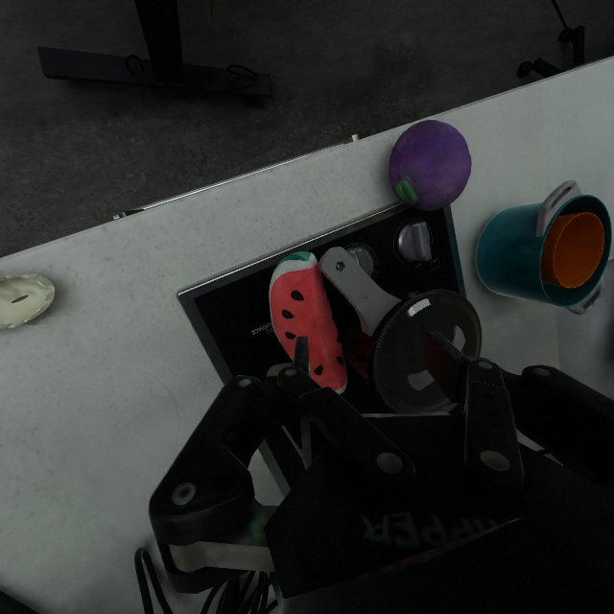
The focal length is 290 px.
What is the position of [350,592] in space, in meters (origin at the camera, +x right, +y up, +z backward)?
(0.006, -0.040, -0.040)

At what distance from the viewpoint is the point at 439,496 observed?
0.07 meters

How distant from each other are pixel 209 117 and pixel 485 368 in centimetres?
117.3

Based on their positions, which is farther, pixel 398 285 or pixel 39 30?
pixel 39 30

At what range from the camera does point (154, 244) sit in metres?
0.23

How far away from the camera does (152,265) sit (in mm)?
237

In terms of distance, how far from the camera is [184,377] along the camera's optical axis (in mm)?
264

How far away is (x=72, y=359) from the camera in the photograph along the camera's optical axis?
0.23 meters

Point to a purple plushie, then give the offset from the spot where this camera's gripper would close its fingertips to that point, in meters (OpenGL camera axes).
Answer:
(422, 157), offset (0.065, 0.150, -0.074)

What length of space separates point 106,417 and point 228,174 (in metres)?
0.99

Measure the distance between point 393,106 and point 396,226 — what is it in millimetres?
1204

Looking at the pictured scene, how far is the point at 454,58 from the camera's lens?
124.8 cm

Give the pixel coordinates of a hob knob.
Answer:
(410, 244)

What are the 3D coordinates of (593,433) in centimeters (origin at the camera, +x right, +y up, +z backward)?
(9.0, -4.0, -9.0)

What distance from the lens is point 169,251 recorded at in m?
0.24

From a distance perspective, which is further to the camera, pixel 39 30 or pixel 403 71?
pixel 403 71

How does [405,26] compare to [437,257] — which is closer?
[437,257]

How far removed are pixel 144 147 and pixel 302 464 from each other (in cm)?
107.3

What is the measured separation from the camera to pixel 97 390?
241mm
